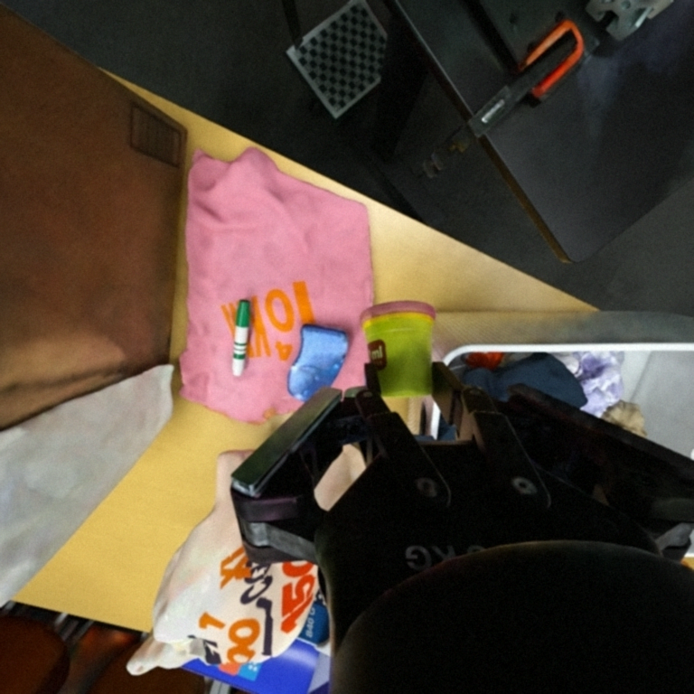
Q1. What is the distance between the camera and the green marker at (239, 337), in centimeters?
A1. 39.1 cm

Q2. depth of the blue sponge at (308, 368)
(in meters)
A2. 0.390 m

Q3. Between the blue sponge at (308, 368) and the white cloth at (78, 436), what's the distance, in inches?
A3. 10.0 in

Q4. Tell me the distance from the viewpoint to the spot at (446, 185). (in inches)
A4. 38.7 in

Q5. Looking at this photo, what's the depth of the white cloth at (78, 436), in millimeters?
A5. 274 mm

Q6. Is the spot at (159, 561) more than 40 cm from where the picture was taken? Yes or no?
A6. Yes

